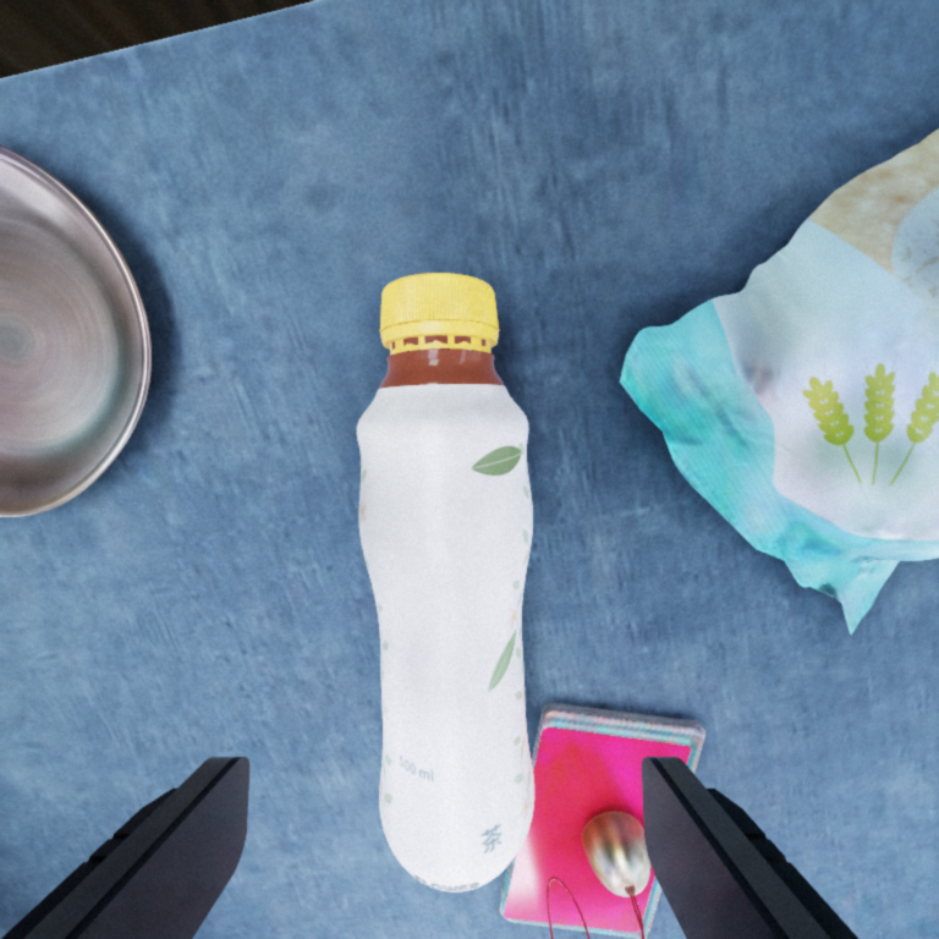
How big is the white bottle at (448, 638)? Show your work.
True span ~ 17.5 cm
Endpoints: (441, 349), (455, 892)
Apparent span = sqrt((455 - 441)**2 + (892 - 349)**2) = 543 px
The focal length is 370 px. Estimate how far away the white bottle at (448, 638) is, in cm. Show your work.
Depth = focal length * true span / apparent span = 370 * 17.5 / 543 = 11.9 cm
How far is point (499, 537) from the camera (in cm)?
10.9
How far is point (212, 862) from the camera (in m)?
0.07
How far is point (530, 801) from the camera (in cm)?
13.8
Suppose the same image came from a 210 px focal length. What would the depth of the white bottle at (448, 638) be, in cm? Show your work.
Depth = focal length * true span / apparent span = 210 * 17.5 / 543 = 6.8 cm
